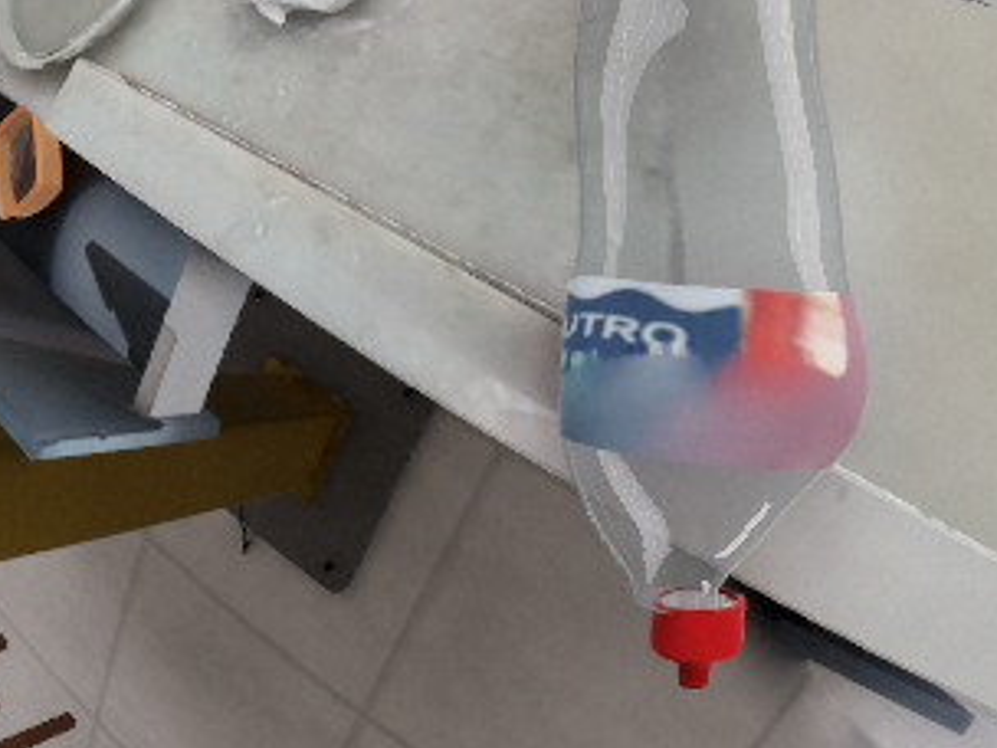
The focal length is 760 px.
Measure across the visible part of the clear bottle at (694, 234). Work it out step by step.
Physical size: about 6.9 cm
Edge pixels: (577, 234), (842, 234)
Apparent size = 842 - 577 = 265 px
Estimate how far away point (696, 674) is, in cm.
18.4
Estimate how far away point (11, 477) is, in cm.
61.8
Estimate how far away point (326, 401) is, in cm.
124.2
